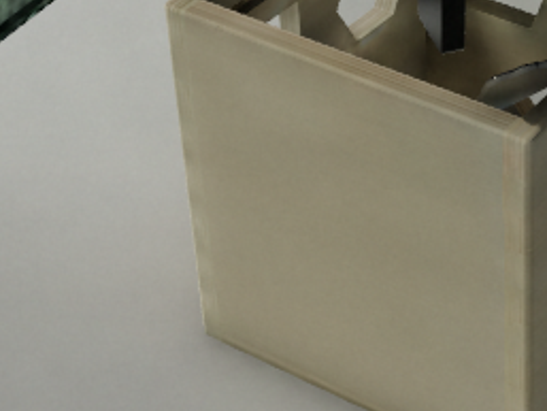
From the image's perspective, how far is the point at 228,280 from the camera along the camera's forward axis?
0.686 metres

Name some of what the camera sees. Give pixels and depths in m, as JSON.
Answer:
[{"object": "cube shaped wooden shape sorter", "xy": [522, 316], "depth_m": 0.596}]

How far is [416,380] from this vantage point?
2.126 feet

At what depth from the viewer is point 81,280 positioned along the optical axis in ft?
2.442

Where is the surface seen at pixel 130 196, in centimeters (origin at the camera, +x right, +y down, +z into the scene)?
(-5.7, -0.4, 78.3)

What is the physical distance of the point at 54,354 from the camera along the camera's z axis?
2.337 feet

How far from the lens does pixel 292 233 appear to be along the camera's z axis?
2.126 feet

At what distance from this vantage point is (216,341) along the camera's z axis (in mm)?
710

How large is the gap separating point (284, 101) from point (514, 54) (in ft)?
0.465

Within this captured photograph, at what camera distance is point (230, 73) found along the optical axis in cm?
62.4

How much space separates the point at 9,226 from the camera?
2.539ft

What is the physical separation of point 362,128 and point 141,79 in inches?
10.51

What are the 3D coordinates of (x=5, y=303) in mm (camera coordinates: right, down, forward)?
(-99, 36, 737)
